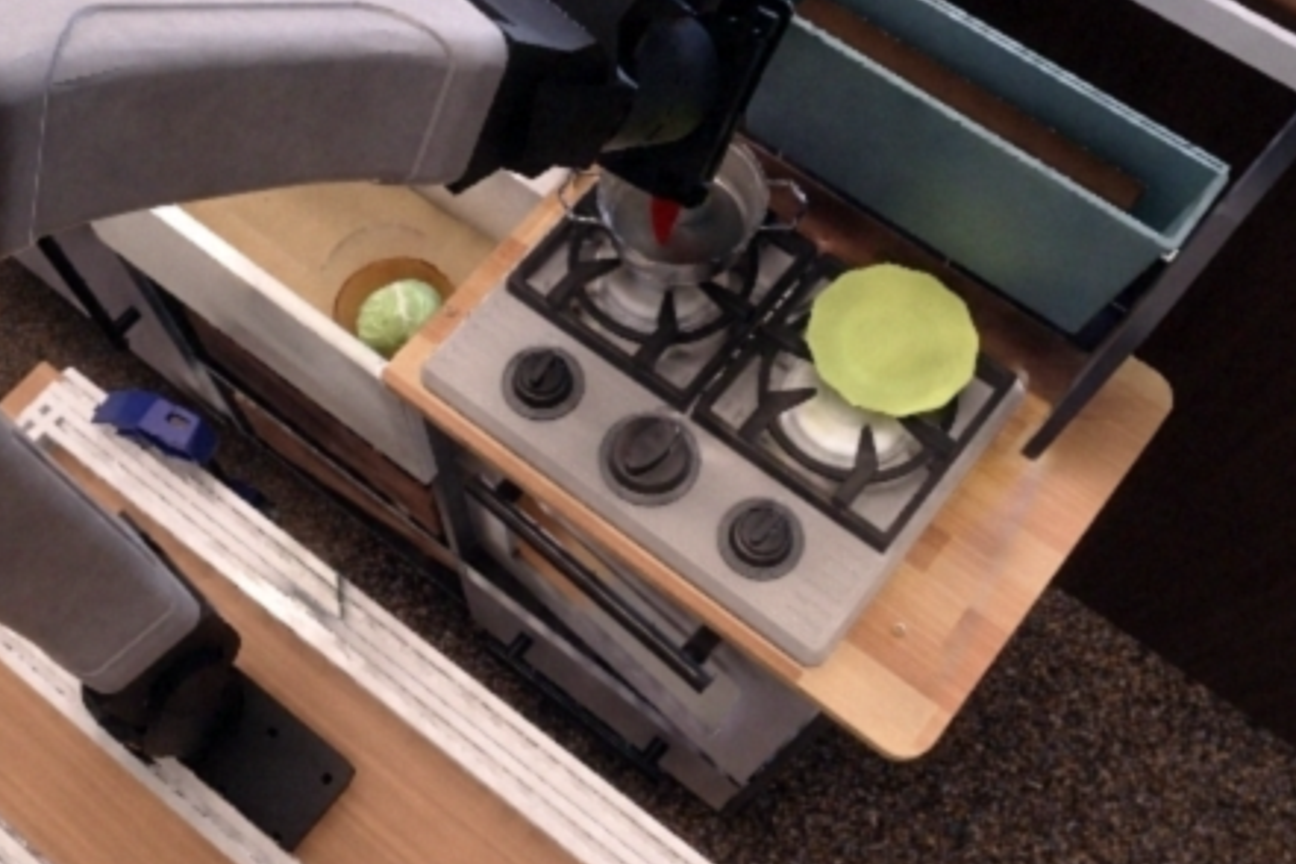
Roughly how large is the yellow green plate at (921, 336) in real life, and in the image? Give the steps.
Actual size: about 9.4 cm
Edge pixels: (811, 319), (975, 360)
Apparent size = sqrt((975 - 811)^2 + (360 - 319)^2) = 169 px
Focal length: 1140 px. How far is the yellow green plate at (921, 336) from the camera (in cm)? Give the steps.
Distance from the camera = focal length * actual size / apparent size = 1140 * 9.4 / 169 = 63.4 cm
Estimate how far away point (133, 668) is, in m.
0.48
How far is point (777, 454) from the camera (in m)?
0.66
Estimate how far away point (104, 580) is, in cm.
43.1
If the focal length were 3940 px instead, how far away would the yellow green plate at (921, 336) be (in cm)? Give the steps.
Distance from the camera = focal length * actual size / apparent size = 3940 * 9.4 / 169 = 219.1 cm
